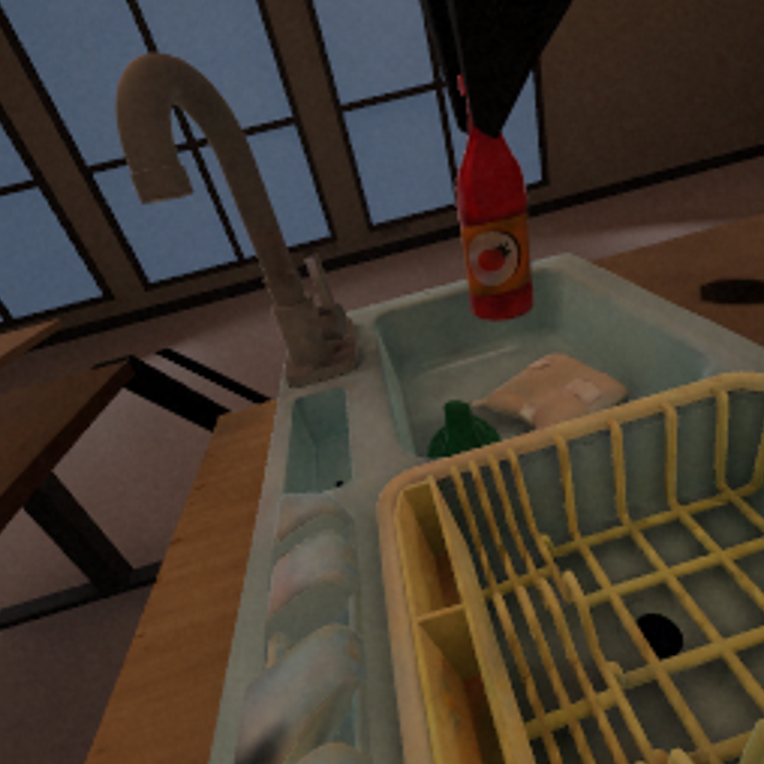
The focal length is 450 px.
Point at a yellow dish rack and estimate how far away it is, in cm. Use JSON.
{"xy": [413, 515], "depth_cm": 19.2}
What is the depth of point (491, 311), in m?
0.23
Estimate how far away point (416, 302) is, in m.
0.39
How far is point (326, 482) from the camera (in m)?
0.27
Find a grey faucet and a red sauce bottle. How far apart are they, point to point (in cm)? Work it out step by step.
Grey faucet: at (341, 356), depth: about 30.7 cm
Red sauce bottle: at (500, 212), depth: about 20.0 cm
Gap in the image plane: about 10.9 cm
Depth gap = 30.7 - 20.0 = 10.7 cm
Straight-line distance = sqrt(gap in the image plane^2 + depth gap^2) = sqrt(10.9^2 + 10.7^2) = 15.3 cm
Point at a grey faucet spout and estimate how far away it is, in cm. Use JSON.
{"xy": [317, 332], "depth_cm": 29.4}
